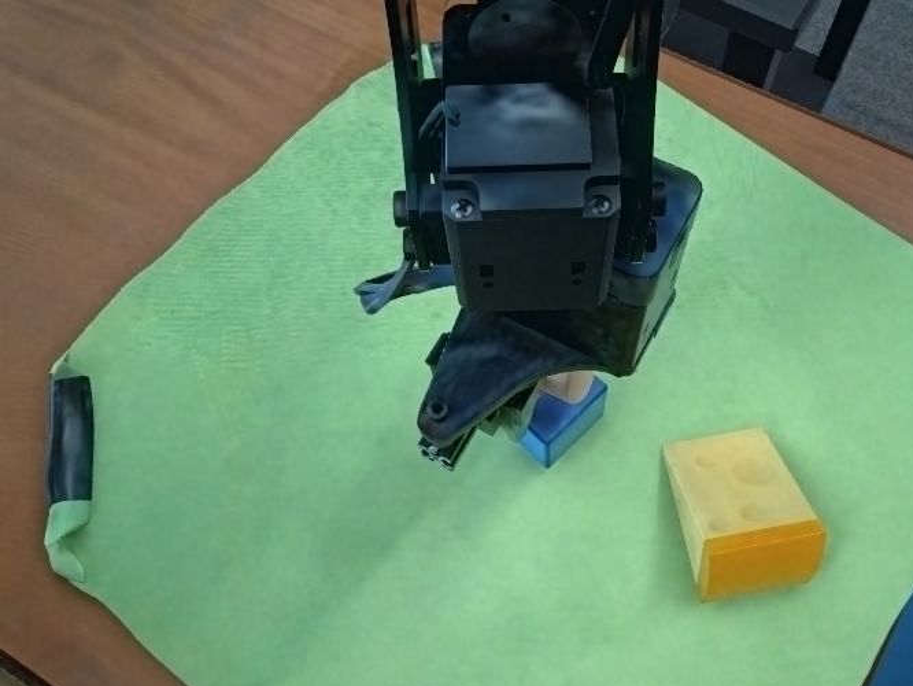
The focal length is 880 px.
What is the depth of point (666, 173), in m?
0.18
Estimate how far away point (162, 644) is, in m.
0.29
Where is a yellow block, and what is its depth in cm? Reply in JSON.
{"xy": [735, 541], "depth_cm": 26.4}
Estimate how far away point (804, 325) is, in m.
0.32
